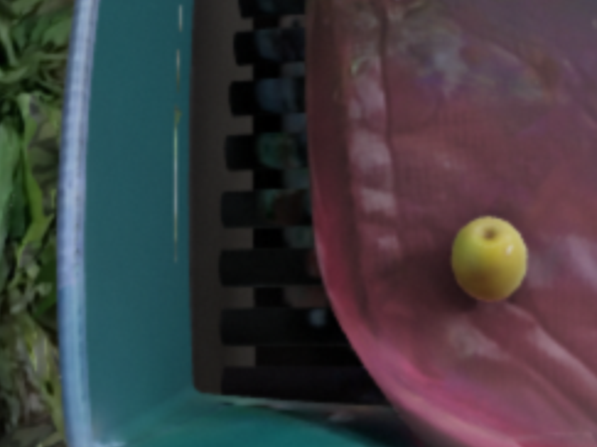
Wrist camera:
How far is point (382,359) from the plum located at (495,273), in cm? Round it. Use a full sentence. Measured point to point, point (382,359) and the plum located at (495,273) are 5 cm apart.
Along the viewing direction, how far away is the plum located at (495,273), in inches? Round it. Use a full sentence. The plum located at (495,273) is at a depth of 7 in.
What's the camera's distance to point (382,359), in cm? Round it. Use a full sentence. The depth of point (382,359) is 20 cm.
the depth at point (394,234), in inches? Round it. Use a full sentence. The camera sees point (394,234) at a depth of 8 in.
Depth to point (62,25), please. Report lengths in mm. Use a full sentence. Relative to the camera, point (62,25) sits at a depth of 260 mm.
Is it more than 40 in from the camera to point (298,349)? nope
